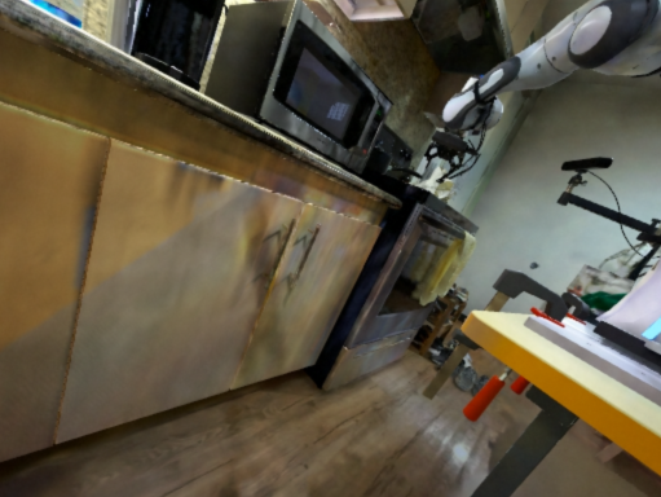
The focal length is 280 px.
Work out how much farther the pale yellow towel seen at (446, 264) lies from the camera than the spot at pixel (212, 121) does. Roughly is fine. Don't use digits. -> eighty-two centimetres
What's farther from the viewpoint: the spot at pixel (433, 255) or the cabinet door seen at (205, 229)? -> the spot at pixel (433, 255)
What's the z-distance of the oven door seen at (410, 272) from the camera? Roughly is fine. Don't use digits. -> one hundred fourteen centimetres
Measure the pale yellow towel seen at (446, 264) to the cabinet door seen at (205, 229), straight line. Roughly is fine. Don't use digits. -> one hundred nine centimetres
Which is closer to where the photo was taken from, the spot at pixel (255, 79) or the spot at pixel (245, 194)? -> the spot at pixel (245, 194)
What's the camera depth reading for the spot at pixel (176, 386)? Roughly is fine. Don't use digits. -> seventy-one centimetres
